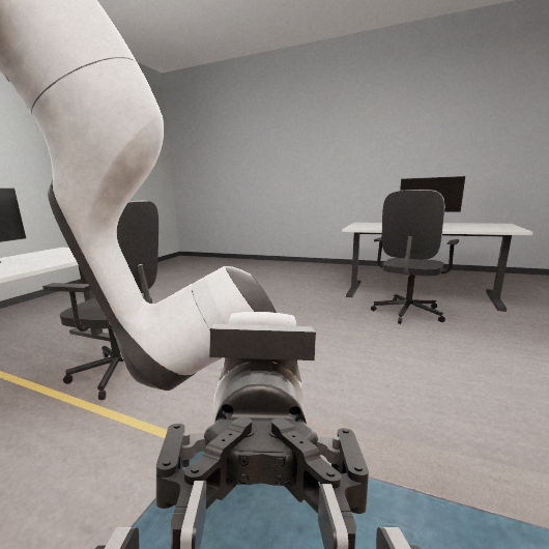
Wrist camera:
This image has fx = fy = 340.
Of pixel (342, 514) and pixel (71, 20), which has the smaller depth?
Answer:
Pixel (342, 514) is in front.
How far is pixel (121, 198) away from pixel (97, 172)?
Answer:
Roughly 35 mm in a straight line.
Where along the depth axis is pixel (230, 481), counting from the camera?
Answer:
Maybe 218 mm.
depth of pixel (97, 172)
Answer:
Somewhere near 311 mm.
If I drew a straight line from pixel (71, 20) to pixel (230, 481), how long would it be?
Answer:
370 mm
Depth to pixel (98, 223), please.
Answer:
It's about 333 mm away.
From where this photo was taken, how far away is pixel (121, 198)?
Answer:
About 341 mm.
